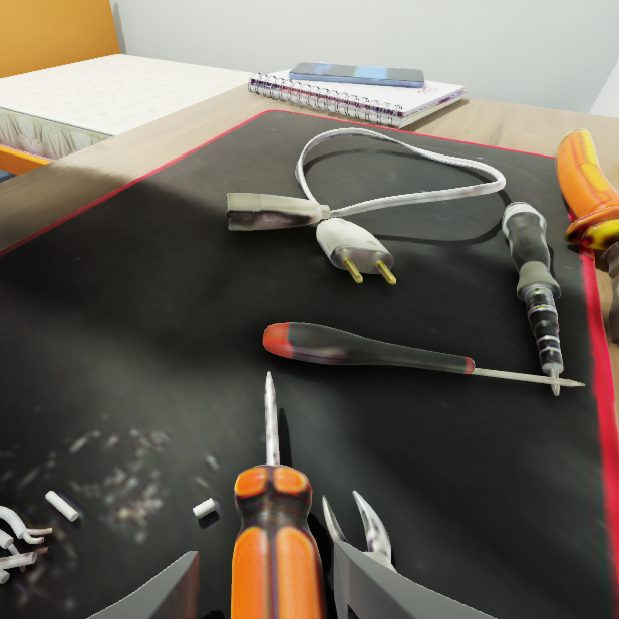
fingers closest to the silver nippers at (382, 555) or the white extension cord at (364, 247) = The silver nippers
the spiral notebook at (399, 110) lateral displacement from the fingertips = Right: 14.1 cm
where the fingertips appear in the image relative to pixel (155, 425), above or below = Below
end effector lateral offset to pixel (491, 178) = Right: 18.3 cm
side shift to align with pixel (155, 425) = Left: 4.0 cm
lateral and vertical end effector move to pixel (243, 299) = Left: 0.9 cm and up: 7.2 cm
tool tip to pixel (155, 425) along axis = 4.3 cm
